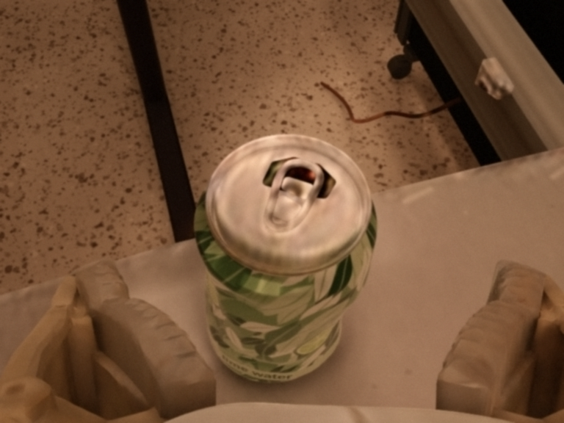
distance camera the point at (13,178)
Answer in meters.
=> 1.397 m
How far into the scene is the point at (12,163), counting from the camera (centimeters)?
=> 141.9 cm
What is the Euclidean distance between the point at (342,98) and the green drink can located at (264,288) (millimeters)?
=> 1355 mm
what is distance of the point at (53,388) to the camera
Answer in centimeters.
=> 11.4 cm
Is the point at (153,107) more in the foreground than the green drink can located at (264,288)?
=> no
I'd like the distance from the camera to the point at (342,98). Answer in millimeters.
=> 1496 mm
